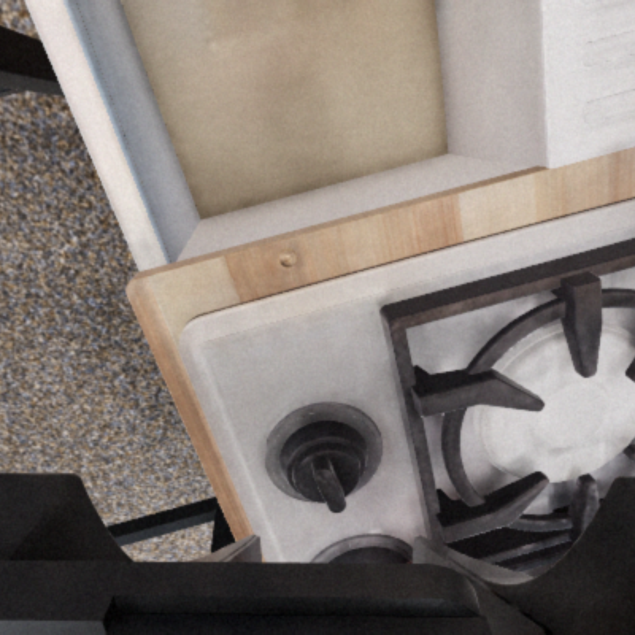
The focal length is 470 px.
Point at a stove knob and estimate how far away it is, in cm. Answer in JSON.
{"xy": [332, 470], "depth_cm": 17.5}
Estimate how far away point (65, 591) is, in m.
0.037
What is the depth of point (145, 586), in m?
0.037
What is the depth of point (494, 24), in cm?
18.6
